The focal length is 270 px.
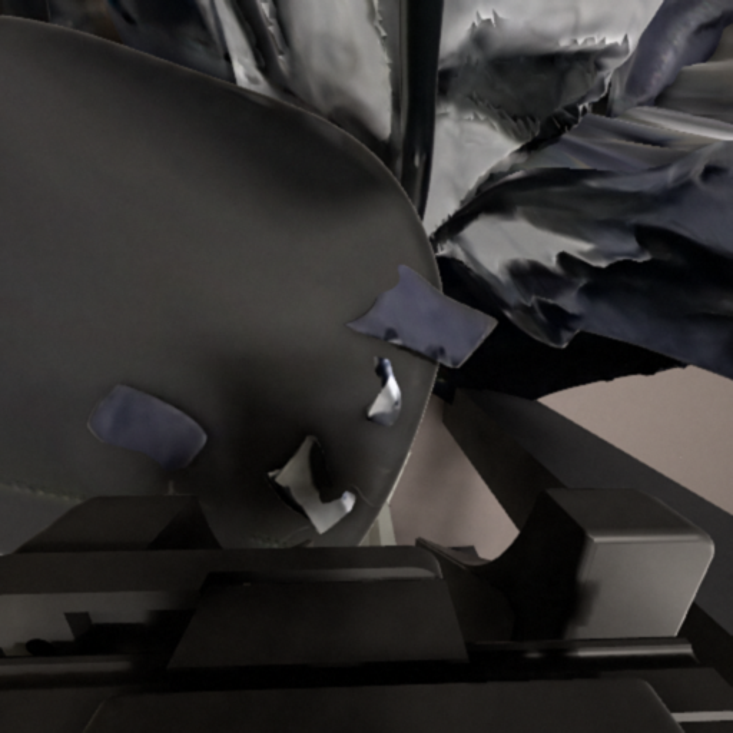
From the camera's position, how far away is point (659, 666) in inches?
1.18

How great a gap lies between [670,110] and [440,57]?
0.603ft

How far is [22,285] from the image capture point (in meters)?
0.180

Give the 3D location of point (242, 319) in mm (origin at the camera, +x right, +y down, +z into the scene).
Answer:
(-90, -34, 194)

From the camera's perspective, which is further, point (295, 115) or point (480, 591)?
point (295, 115)

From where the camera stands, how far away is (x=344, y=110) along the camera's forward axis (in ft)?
0.681

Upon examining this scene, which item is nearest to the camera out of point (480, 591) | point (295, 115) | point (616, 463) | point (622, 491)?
point (622, 491)

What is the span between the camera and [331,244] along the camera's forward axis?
184mm

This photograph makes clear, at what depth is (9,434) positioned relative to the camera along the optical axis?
0.667 feet

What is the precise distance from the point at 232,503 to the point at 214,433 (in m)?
0.068

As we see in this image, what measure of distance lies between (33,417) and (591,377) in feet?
2.126

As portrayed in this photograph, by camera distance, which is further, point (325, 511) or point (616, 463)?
point (616, 463)

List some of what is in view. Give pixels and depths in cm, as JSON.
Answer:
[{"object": "dark blue scrap", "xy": [423, 318], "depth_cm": 18.5}, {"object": "small scrap", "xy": [385, 414], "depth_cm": 20.3}, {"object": "fabric scrap", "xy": [294, 491], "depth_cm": 21.2}]

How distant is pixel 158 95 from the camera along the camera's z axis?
15.8cm

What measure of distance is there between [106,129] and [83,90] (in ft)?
0.068

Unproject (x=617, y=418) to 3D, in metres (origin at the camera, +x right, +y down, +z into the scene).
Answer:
(0.771, 0.160, 0.815)

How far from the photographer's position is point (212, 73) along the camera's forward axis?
12.89 inches

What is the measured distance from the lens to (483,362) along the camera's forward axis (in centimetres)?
57.1
